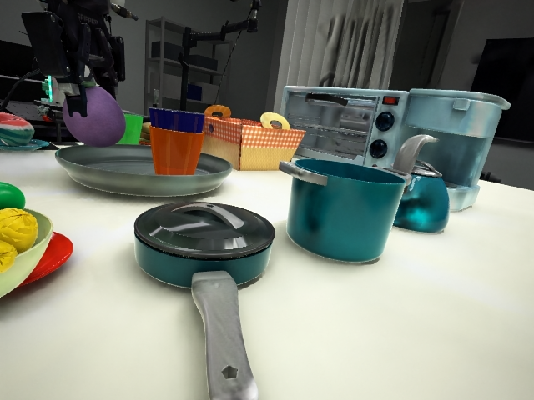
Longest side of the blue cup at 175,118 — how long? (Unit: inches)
2.8

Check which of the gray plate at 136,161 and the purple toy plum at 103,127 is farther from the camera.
gray plate

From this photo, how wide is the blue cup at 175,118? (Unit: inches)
1.1

